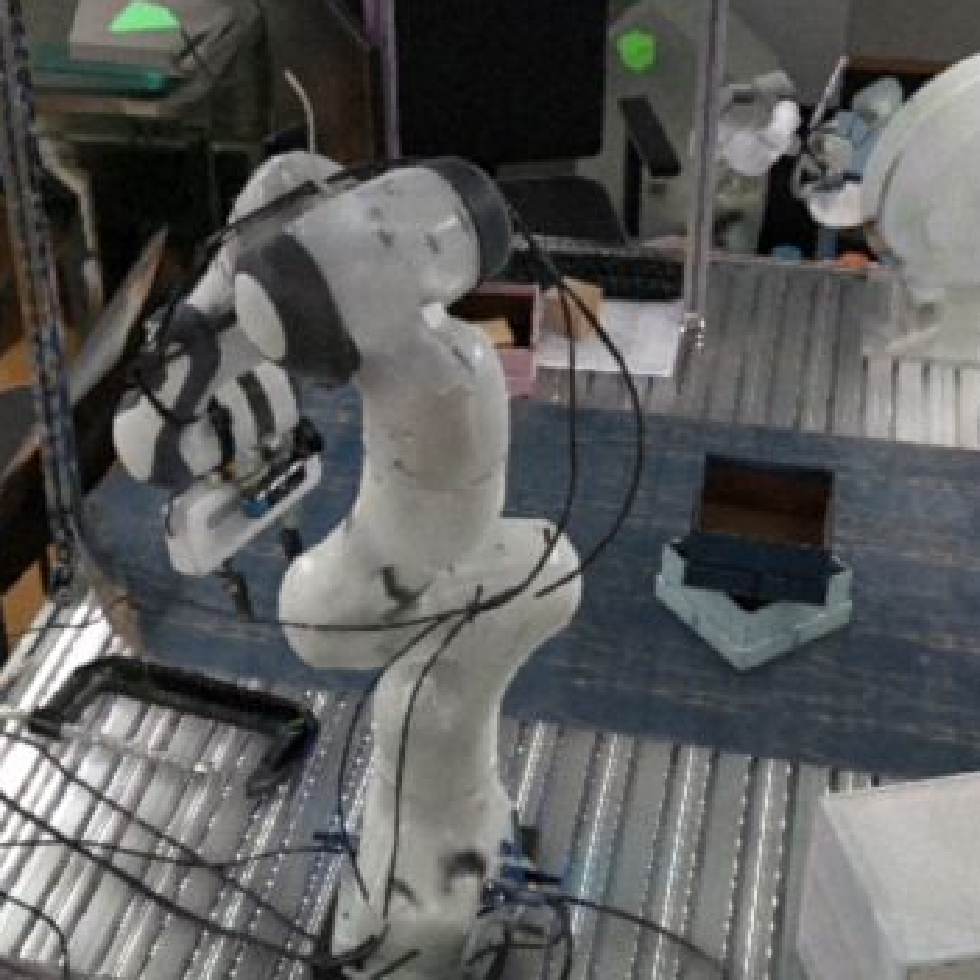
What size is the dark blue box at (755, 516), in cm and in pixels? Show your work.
Real span ≈ 15.1 cm
Edges: (695, 508), (831, 528)
Apparent span = sqrt((831 - 695)^2 + (528 - 508)^2) = 137 px
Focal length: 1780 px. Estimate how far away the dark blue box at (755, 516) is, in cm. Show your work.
Distance = focal length * real span / apparent span = 1780 * 15.1 / 137 = 196.2 cm
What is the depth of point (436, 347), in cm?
127.2
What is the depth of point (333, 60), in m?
2.220
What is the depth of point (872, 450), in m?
2.243
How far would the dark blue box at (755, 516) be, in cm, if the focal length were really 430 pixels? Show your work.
Distance = focal length * real span / apparent span = 430 * 15.1 / 137 = 47.4 cm
